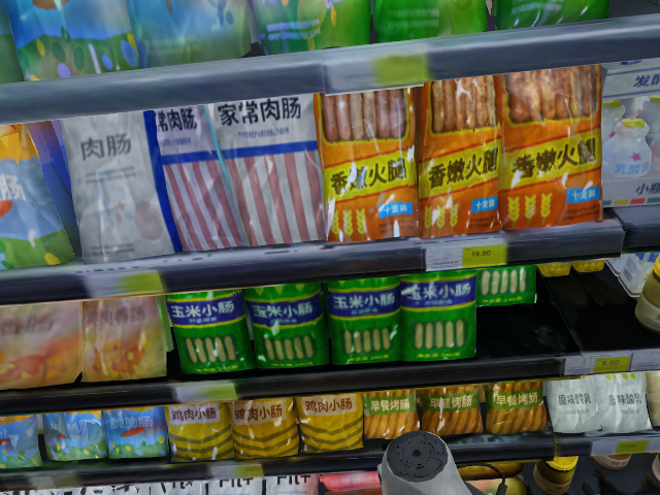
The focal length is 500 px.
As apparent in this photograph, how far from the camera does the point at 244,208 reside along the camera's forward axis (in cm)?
60.2

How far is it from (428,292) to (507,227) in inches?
5.71

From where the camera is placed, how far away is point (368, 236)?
60.2 centimetres

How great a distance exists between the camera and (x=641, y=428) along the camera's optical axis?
2.781 ft

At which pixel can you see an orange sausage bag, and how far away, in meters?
(452,190), 0.572 meters

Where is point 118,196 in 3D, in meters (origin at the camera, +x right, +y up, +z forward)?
(-0.247, 0.060, 0.580)

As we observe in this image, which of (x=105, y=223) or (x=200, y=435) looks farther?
(x=200, y=435)

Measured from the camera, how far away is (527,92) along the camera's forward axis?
1.795 ft

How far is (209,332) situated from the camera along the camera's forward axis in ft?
2.32

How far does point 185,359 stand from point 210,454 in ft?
0.81

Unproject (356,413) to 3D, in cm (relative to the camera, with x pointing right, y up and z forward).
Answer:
(4.5, -28.5, 85.6)

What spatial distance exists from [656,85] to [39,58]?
687 mm

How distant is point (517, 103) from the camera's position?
54.9 centimetres

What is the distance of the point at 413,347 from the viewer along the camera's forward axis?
0.71 meters

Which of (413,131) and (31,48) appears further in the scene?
(413,131)

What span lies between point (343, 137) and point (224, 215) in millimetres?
171

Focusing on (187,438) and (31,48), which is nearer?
(31,48)

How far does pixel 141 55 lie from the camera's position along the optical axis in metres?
0.47
